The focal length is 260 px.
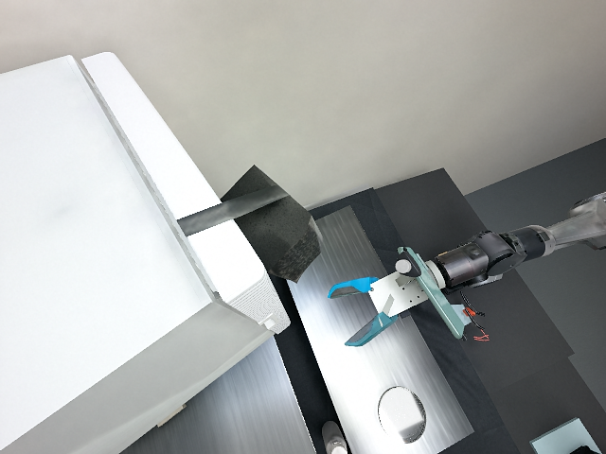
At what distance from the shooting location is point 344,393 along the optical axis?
0.59m

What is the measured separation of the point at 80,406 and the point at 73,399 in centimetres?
2.3

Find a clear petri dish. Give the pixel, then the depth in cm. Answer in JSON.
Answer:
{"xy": [396, 403], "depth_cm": 56.2}

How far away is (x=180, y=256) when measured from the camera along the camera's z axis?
20.0cm

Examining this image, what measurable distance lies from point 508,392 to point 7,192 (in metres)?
1.12

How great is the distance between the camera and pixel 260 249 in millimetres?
242

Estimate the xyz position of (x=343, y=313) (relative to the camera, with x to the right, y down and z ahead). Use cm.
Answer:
(10.1, 21.8, 65.8)

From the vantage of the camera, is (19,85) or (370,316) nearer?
(19,85)

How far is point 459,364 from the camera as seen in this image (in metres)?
0.75

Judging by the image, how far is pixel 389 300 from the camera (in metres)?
0.48

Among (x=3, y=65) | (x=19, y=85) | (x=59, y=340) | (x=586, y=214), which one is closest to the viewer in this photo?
(x=59, y=340)

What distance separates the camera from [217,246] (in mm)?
210

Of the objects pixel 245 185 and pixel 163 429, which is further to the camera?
pixel 163 429

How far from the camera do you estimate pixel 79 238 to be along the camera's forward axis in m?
0.20

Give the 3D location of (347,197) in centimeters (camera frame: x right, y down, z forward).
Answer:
(16.3, -11.1, 97.0)

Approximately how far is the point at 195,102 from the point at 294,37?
19.4 centimetres

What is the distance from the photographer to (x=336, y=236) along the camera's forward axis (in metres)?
0.74

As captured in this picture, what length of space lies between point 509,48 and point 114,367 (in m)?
0.97
